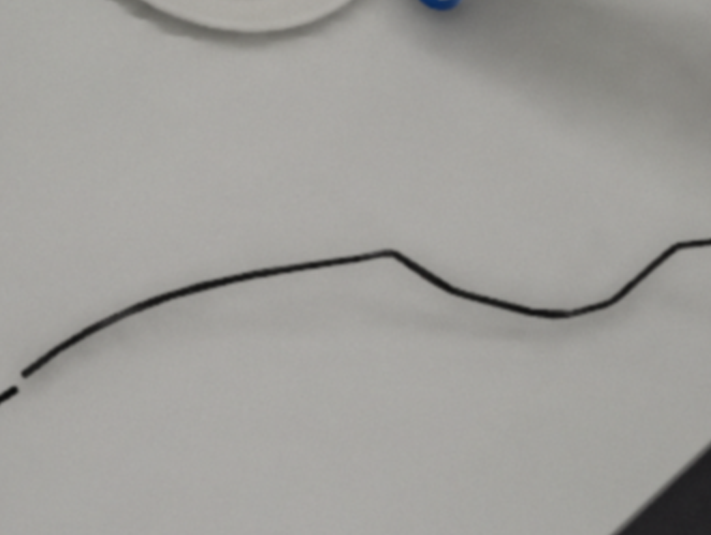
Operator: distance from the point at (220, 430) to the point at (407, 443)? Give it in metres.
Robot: 0.09
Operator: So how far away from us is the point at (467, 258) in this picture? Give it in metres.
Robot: 2.14
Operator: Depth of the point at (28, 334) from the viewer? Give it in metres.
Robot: 2.06
